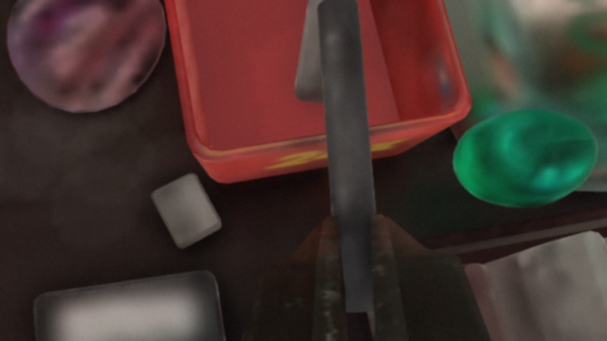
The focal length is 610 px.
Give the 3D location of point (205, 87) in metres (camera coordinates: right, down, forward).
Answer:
(-0.038, -0.032, 0.233)

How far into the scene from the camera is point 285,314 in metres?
0.090

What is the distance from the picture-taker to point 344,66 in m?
0.137

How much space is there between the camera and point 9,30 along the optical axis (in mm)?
232

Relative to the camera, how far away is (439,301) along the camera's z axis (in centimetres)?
8.9

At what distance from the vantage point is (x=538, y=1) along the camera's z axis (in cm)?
19.5

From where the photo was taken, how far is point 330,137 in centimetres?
13.7

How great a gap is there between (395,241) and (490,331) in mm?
73

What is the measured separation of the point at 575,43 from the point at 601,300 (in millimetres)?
83

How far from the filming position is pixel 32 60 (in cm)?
23.0

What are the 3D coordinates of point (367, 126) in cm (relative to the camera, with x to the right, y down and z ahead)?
(1.5, -1.0, 13.8)

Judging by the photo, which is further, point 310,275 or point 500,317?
point 500,317

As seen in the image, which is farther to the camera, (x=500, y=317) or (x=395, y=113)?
(x=395, y=113)

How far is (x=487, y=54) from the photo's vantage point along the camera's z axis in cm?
19.9

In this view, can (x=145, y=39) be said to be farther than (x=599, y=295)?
Yes

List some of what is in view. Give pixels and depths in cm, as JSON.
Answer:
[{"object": "small grey block", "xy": [201, 219], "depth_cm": 21.4}]

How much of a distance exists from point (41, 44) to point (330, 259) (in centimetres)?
17.7
